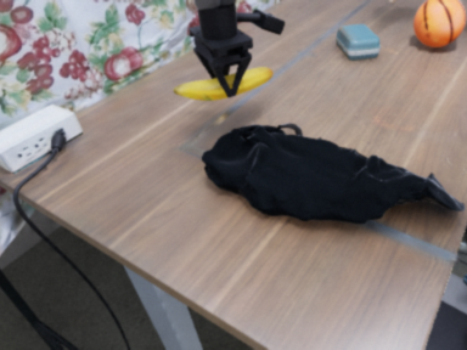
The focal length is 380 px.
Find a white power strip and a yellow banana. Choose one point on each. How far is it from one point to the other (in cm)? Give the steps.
White power strip: pixel (27, 147), depth ≈ 64.1 cm
Yellow banana: pixel (197, 88), depth ≈ 62.5 cm
Offset across the image ≈ 30.5 cm
Depth offset = 64.1 - 62.5 = 1.6 cm
Distance = sqrt(offset across the image^2 + depth offset^2) = sqrt(30.5^2 + 1.6^2) = 30.5 cm
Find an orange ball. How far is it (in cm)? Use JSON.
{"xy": [438, 16], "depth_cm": 87.2}
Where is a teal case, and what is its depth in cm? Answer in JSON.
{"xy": [359, 44], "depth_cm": 88.4}
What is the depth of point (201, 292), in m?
0.456
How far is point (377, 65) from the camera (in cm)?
89.3
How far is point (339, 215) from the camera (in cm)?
49.6
